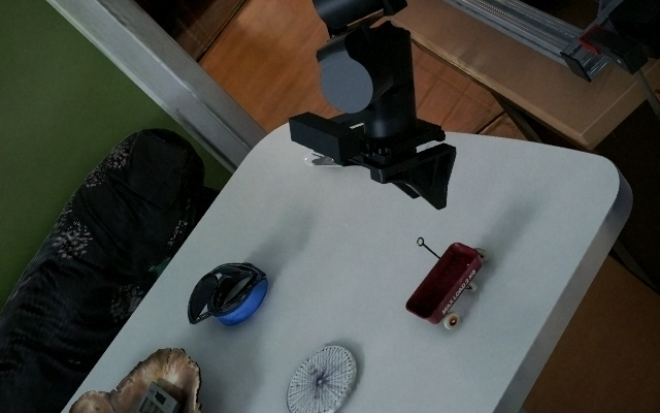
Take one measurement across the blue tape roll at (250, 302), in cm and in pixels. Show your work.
Physical size ≈ 8.0 cm
Edge pixels: (221, 323), (266, 290)
Apparent size = √((266 − 221)² + (323 − 290)²) = 56 px
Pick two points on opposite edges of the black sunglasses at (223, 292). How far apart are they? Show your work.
Physical size ≈ 5.8 cm
Edge pixels: (209, 271), (231, 304)
Apparent size = √((231 − 209)² + (304 − 271)²) = 40 px
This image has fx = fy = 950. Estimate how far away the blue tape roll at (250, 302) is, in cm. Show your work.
Distance = focal length × physical size ÷ apparent size = 950 × 8.0 ÷ 56 = 135.7 cm
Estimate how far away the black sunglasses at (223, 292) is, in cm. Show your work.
Distance = focal length × physical size ÷ apparent size = 950 × 5.8 ÷ 40 = 137.8 cm
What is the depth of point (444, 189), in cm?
105.4
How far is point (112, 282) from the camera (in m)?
1.948
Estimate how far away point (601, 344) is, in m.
1.875
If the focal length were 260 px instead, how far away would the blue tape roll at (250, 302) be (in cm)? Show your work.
Distance = focal length × physical size ÷ apparent size = 260 × 8.0 ÷ 56 = 37.1 cm
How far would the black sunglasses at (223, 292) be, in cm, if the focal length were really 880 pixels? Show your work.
Distance = focal length × physical size ÷ apparent size = 880 × 5.8 ÷ 40 = 127.6 cm
